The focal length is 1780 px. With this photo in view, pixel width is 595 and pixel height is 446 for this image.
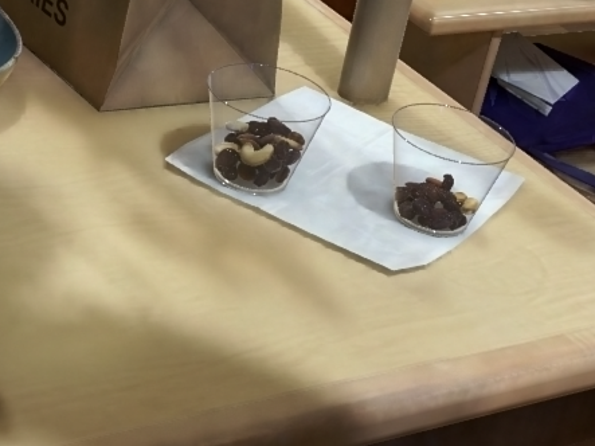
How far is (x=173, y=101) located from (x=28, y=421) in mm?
429

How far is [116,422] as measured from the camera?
3.256ft

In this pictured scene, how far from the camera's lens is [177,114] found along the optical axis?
1.340m

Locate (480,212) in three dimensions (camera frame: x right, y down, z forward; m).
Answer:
(0.132, -0.007, 1.296)

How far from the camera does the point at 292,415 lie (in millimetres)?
1036

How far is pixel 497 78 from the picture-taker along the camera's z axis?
2837 millimetres

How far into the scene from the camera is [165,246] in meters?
1.169

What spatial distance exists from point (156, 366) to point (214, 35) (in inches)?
15.34

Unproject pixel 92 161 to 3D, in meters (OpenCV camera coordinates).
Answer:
(-0.145, -0.043, 1.247)

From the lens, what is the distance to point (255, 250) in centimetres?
118.9

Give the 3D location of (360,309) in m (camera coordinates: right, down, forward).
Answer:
(0.041, 0.056, 1.152)

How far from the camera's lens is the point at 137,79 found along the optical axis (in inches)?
52.41

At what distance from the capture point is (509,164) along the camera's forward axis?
4.548 feet

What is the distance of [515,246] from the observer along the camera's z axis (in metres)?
1.271

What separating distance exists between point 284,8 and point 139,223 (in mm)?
434
